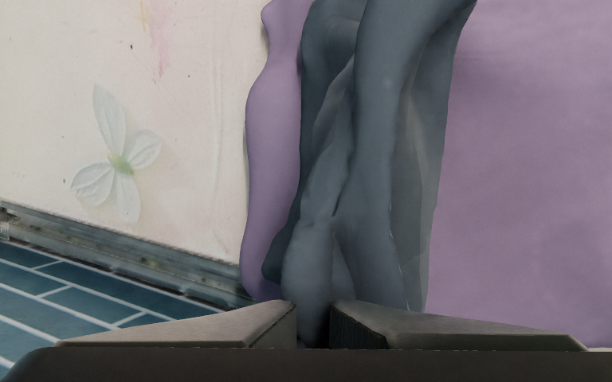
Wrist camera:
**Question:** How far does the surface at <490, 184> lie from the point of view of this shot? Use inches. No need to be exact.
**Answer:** From the lens, the surface at <490, 184> is about 12 inches away.

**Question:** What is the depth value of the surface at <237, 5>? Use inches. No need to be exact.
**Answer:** The camera's distance to the surface at <237, 5> comes out to 16 inches.

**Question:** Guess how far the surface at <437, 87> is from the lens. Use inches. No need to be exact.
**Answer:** The depth of the surface at <437, 87> is 9 inches.

